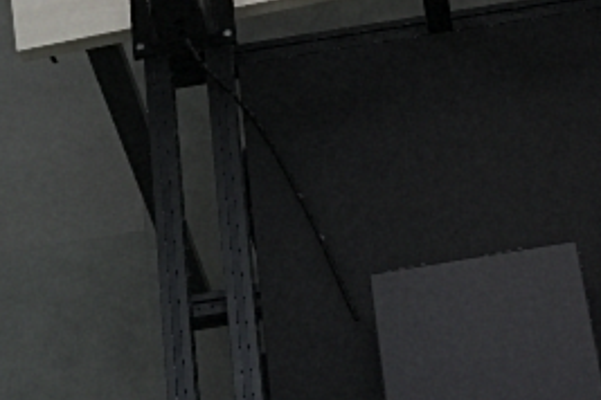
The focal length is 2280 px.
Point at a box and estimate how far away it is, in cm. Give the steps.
Location: (505, 349)
Edge pixels: (382, 394), (598, 358)
Size in pixels = sqrt((598 - 382)^2 + (394 - 358)^2) = 219 px
Actual size: about 23.0 cm
Distance = focal length * actual size / size in pixels = 2280 * 23.0 / 219 = 239.5 cm
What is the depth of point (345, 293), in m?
2.54
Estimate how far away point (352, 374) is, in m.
2.49
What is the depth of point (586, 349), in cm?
241.5
